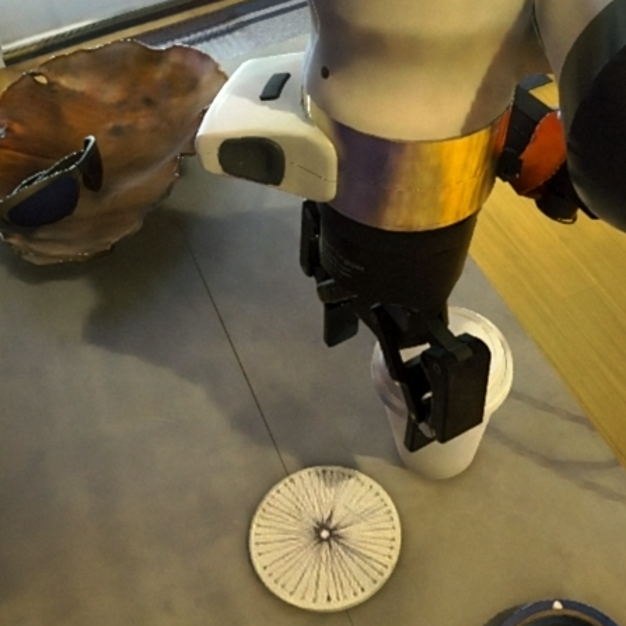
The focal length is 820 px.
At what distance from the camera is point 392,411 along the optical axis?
505 millimetres

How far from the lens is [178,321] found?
27.49 inches

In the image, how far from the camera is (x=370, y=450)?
1.982 ft

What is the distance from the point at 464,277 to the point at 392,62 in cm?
42.5

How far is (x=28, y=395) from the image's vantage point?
26.22 inches

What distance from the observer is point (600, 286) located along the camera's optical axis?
162.7 cm

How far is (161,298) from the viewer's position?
716 millimetres

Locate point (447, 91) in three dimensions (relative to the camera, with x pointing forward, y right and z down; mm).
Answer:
(298, 49, -81)

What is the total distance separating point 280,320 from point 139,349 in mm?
119

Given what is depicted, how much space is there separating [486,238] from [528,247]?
9.0 cm

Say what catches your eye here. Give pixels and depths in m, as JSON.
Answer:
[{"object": "dark sunglasses", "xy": [42, 189], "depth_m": 0.726}, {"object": "white round disc", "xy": [324, 520], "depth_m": 0.564}]

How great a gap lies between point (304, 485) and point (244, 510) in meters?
0.05

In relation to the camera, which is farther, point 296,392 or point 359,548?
point 296,392

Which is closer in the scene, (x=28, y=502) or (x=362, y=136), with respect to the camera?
(x=362, y=136)

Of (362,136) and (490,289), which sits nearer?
(362,136)

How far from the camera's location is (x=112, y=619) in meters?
0.55

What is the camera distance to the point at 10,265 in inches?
29.84

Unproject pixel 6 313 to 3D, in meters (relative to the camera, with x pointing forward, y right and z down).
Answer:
(0.723, -0.264, 0.000)
